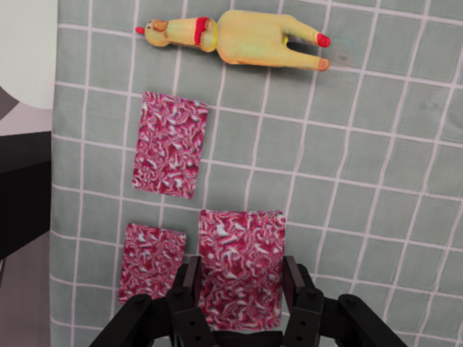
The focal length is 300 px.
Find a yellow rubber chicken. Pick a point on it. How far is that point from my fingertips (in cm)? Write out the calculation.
Where the fingertips would meet: pixel (241, 271), depth ≈ 19.6 cm
Yellow rubber chicken: pixel (232, 41), depth ≈ 21.9 cm
Forward = object depth - fingertip depth = 21.9 - 19.6 = 2.3 cm
Right of the fingertips ≈ -0.6 cm
Down from the fingertips ≈ -16.2 cm
Distance = √(forward² + right² + down²) = √(2.3² + (-0.6)² + (-16.2)²) = 16.4 cm
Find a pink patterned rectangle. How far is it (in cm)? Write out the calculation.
Position in the image: (172, 157)
Opposite edges: (160, 193), (176, 97)
Size in the image = √((176 - 160)² + (193 - 97)²) = 97 px
Physical size ≈ 8.6 cm
Distance from the camera = focal length · physical size / size in the image = 300 · 8.6 / 97 = 26.6 cm
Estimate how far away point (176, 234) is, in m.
0.275
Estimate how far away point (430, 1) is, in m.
0.234
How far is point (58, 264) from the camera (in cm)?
28.9
